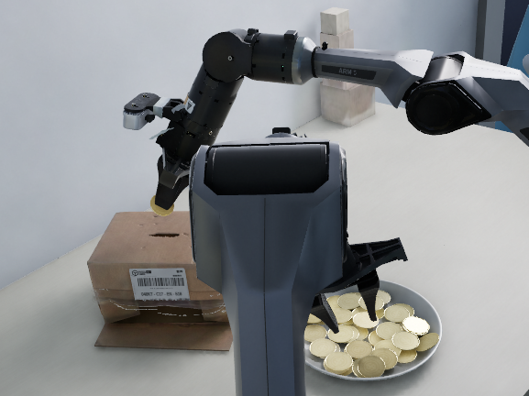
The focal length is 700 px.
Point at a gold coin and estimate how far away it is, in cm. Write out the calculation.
Position in the image: (369, 363)
Edge pixels: (356, 366), (385, 366)
Apparent size = 385 - 356 = 29 px
True size ≈ 3.4 cm
Distance from the camera = focal length * true size / apparent size = 700 * 3.4 / 29 = 82.1 cm
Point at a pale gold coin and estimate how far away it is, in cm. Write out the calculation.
Position in the image: (399, 341)
Edge pixels: (391, 341), (419, 341)
Apparent size = 419 - 391 = 28 px
True size ≈ 3.5 cm
Distance from the camera = focal length * true size / apparent size = 700 * 3.5 / 28 = 87.5 cm
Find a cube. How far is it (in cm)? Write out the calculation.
Position in the image: (335, 23)
Edge pixels: (321, 21), (349, 21)
Apparent size = 349 - 321 = 28 px
True size ≈ 5.6 cm
Distance from the camera = focal length * true size / apparent size = 700 * 5.6 / 28 = 140.0 cm
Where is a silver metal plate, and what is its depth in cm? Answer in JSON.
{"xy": [418, 301], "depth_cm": 94.5}
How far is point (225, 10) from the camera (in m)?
1.260
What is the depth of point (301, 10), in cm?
140.0
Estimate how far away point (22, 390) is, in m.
0.900
